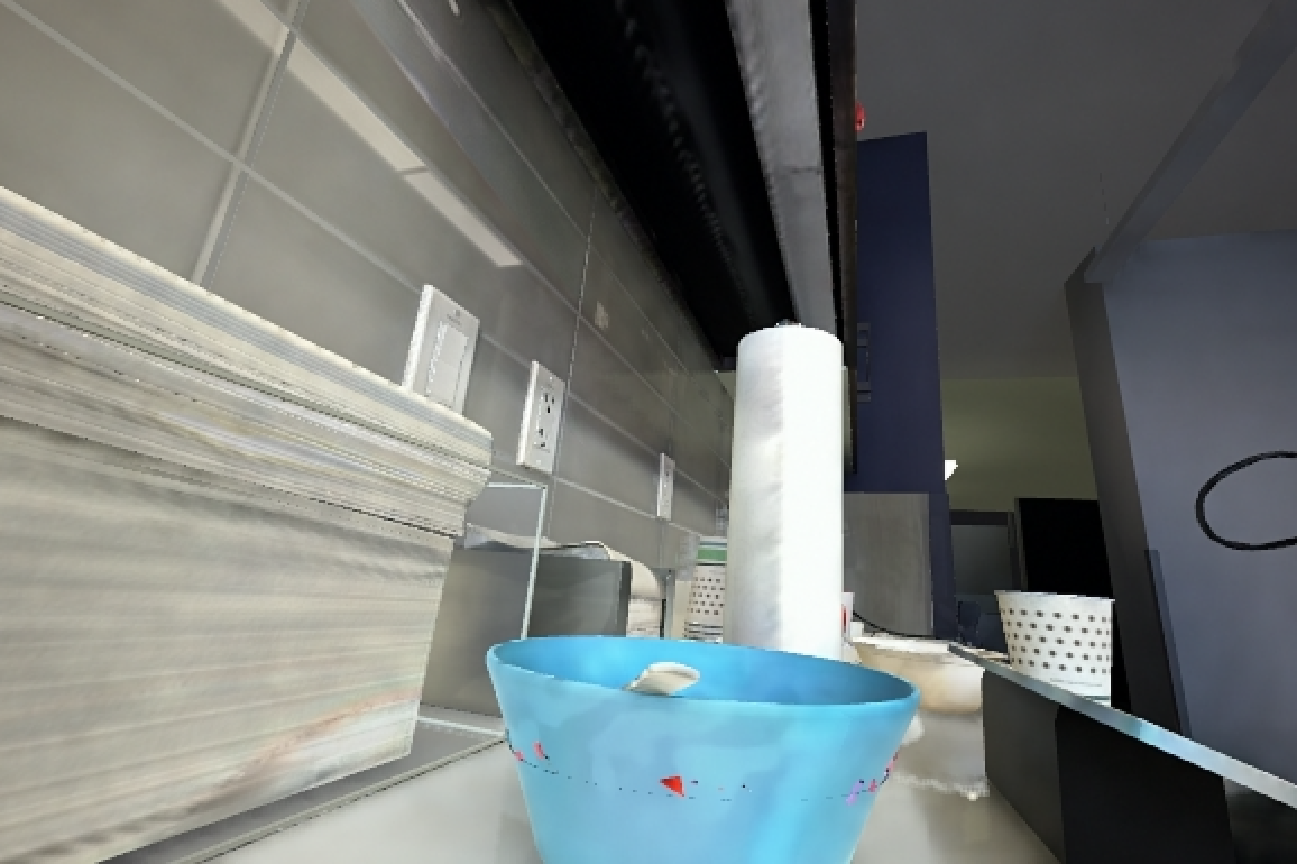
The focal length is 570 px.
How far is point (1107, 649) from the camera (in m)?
0.467
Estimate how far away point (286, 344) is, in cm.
22.0
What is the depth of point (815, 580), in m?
0.445
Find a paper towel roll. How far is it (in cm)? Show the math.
Location: (784, 465)
Edge pixels: (729, 493), (840, 493)
Size in pixels = 840 − 729 = 111 px
Real size ≈ 9.3 cm
Depth = focal length × real size ÷ size in pixels = 570 × 9.3 ÷ 111 = 47.8 cm
